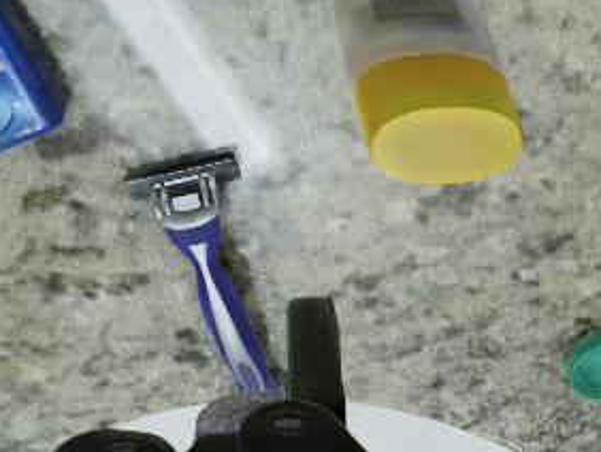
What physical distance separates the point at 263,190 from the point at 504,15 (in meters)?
0.103

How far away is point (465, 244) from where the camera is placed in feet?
1.278

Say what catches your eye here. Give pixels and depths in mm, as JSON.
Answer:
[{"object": "purple razor", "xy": [214, 299], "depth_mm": 374}]

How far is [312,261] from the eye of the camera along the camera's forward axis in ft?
1.285

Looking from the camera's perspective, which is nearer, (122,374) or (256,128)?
(256,128)

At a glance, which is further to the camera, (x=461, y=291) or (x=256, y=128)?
(x=461, y=291)

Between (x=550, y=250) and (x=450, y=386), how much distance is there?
75 millimetres

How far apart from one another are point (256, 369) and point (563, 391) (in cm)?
13.0

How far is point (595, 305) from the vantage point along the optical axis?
16.04 inches

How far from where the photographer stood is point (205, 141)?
363 millimetres

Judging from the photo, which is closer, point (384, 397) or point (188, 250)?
point (188, 250)

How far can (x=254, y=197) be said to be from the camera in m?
0.376

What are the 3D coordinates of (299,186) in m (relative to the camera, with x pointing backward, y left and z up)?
(-0.374, 0.000, 0.014)

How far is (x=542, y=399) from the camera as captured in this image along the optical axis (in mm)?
434

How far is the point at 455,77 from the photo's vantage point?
0.241 meters

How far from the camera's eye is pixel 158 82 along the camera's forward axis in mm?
350

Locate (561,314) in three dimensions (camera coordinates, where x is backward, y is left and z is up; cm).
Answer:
(-40.9, -10.3, -3.5)

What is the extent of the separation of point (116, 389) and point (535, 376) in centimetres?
16.9
